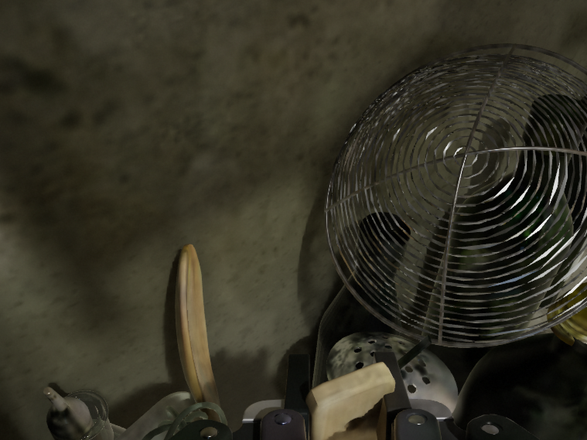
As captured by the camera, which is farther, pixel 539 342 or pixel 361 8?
pixel 539 342

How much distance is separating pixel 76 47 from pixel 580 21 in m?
0.330

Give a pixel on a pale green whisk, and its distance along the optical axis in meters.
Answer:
[179, 421], 0.232 meters

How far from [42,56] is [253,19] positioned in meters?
0.078

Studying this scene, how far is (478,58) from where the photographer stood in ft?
0.935

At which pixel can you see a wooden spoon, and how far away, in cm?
(188, 352), 24.5 cm

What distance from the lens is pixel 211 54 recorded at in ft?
0.745

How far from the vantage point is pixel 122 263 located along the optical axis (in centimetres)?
26.4

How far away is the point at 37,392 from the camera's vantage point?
280mm

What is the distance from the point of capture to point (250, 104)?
0.834 feet

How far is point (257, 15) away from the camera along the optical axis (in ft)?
0.752

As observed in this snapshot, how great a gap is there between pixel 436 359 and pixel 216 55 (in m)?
0.185

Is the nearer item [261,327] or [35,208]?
[35,208]

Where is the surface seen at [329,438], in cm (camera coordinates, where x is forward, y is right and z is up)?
(18.5, 1.1, -6.6)

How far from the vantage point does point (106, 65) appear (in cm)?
20.4

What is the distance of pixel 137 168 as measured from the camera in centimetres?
23.8

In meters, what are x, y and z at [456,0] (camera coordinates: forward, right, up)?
(0.297, 0.081, 0.109)

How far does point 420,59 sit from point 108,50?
0.167 m

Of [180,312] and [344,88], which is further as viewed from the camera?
[344,88]
